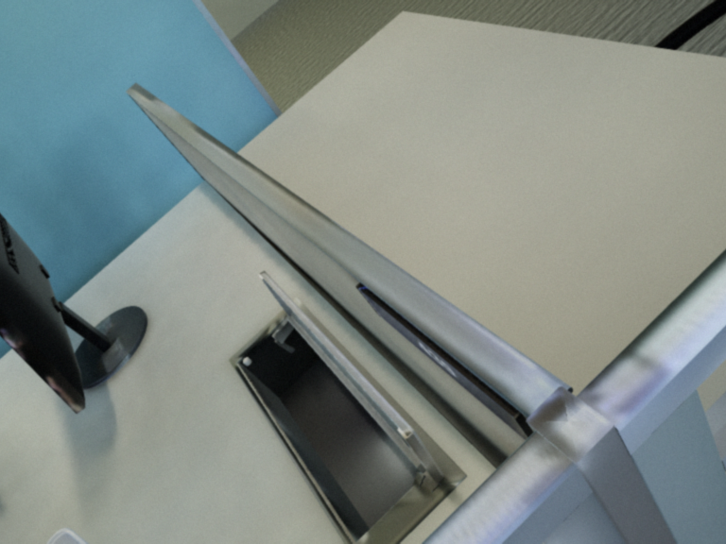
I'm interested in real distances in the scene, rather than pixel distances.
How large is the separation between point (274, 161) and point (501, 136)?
0.605 meters

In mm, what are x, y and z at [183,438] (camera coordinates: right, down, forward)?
(-290, 270, 1034)

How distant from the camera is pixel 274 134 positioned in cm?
163.7

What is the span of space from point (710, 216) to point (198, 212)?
1.128 metres

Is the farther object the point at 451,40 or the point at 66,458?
the point at 451,40

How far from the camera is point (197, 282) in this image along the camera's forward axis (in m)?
1.342

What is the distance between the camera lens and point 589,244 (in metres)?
0.872

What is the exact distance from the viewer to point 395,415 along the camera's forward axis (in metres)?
0.719

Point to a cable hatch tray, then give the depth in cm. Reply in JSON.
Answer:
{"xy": [374, 494], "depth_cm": 94.1}

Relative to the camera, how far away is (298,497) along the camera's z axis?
84.0 cm

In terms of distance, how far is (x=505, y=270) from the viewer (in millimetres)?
919

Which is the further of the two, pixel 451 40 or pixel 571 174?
pixel 451 40

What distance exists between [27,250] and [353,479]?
0.839 meters

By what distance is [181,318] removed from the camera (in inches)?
50.43

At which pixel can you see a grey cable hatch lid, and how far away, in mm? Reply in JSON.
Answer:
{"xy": [409, 441], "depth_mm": 694}

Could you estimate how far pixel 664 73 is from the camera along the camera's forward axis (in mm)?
1025

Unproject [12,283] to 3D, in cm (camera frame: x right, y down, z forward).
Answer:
(-55.2, 1.9, 100.1)

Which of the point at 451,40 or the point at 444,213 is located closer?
the point at 444,213

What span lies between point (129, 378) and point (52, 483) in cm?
22.2
